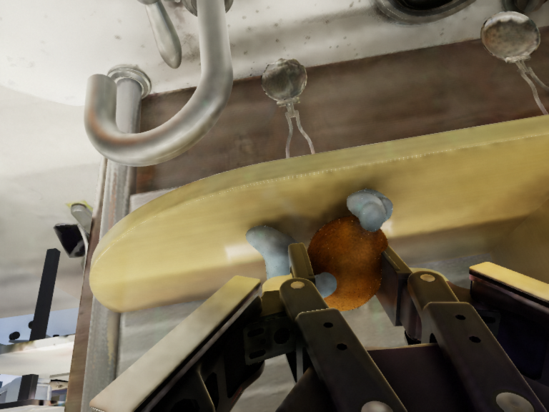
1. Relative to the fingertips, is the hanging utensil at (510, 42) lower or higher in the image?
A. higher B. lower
A
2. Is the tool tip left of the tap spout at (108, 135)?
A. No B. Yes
A
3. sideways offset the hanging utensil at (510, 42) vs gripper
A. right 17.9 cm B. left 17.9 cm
A
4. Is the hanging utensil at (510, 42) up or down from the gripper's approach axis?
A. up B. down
A
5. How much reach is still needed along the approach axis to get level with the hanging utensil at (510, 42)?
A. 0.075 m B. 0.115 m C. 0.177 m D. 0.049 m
C
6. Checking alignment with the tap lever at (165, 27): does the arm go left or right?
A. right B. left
B
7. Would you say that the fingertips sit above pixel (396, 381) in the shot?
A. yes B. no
A
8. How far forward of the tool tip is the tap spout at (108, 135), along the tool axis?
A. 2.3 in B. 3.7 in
A
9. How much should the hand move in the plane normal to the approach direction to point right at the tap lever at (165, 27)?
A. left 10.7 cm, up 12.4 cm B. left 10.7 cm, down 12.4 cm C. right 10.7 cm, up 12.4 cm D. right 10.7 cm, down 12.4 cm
A
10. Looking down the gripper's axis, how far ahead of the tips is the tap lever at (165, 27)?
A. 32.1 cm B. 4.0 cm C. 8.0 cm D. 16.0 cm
D
